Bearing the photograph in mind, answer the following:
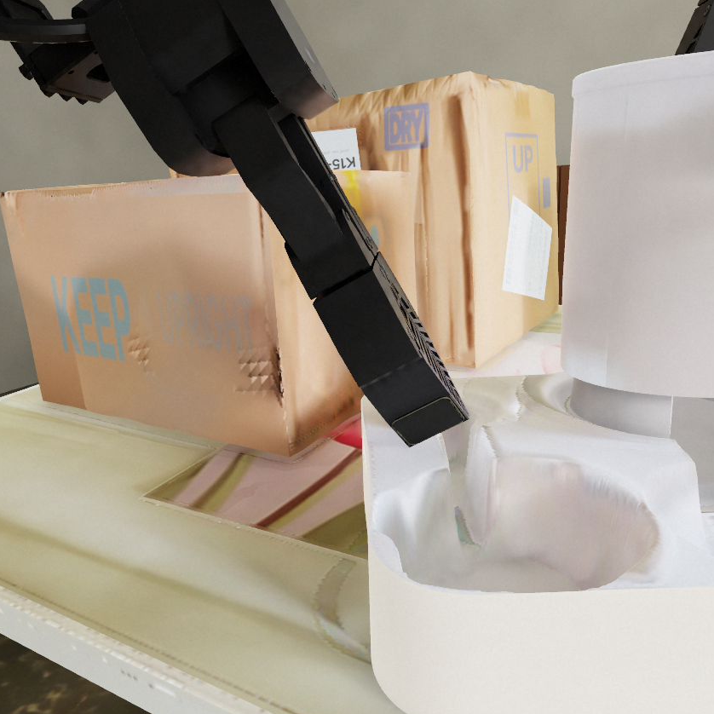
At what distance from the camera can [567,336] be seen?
28.0cm

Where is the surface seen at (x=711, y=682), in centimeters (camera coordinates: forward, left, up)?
(17.1, -9.7, -8.9)

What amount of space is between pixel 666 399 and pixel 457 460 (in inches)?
4.02

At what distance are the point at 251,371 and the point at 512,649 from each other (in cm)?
21.6

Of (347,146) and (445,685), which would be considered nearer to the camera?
(445,685)

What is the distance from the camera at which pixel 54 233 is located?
1.325 feet

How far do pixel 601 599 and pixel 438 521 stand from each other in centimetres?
7.8

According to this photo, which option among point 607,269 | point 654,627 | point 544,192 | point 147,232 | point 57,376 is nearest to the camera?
point 654,627

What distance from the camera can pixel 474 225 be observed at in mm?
465

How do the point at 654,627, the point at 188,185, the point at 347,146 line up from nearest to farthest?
1. the point at 654,627
2. the point at 188,185
3. the point at 347,146

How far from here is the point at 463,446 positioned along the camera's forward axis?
30.9 centimetres

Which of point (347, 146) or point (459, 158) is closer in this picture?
point (459, 158)

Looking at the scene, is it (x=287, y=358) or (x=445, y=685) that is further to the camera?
(x=287, y=358)

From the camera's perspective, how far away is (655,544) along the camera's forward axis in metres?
0.18

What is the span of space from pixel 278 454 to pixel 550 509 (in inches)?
6.53

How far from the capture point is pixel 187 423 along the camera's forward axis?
1.263ft

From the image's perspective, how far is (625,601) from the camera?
6.48 inches

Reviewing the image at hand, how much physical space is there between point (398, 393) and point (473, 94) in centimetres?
30.7

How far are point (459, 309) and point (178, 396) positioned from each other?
222 mm

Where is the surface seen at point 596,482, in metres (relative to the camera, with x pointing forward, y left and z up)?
(0.226, -0.087, -0.046)

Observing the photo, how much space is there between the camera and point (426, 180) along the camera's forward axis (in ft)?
1.55

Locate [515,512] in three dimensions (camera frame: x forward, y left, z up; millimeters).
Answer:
(243, -62, -61)

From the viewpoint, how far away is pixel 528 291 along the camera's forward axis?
0.56 meters
